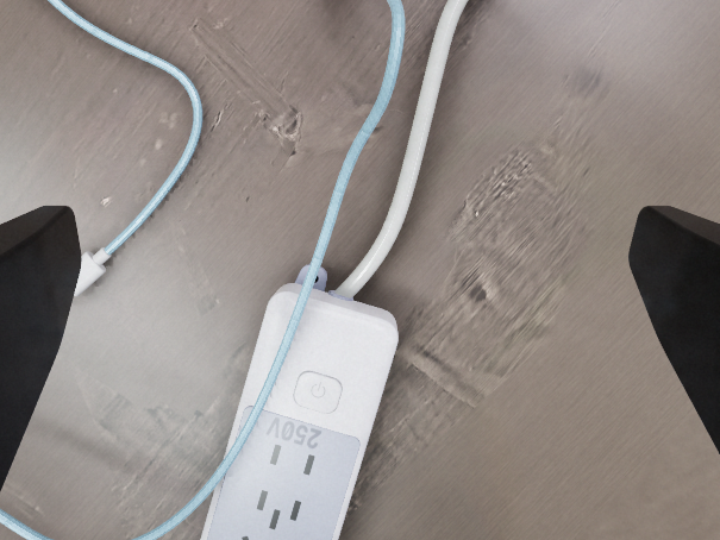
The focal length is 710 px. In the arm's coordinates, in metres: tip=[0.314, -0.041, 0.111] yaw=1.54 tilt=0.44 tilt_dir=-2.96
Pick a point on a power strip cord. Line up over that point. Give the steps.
Power strip cord: pixel (350, 290)
Going straight down, the gripper lands at: (369, 199)
Gap right in the picture ≈ -0.007 m
Gap up in the picture ≈ -0.034 m
Picture right, in the arm's axes = (cos(yaw), sin(yaw)) = (cos(1.54), sin(1.54)) = (0.031, 1.000)
Picture up, in the arm's axes = (-sin(yaw), cos(yaw)) = (-1.000, 0.031)
Move = gap right · picture right + gap up · picture up = -0.007 · (0.031, 1.000) + (-0.034) · (-1.000, 0.031) = (0.034, -0.008) m
New position = tip + move = (0.314, -0.041) + (0.034, -0.008) = (0.348, -0.049) m
Length of the move = √(0.034² + (-0.008)²) = 0.035 m
Lined up before the move (within 0.02 m)? 0.035 ≥ 0.02, so no
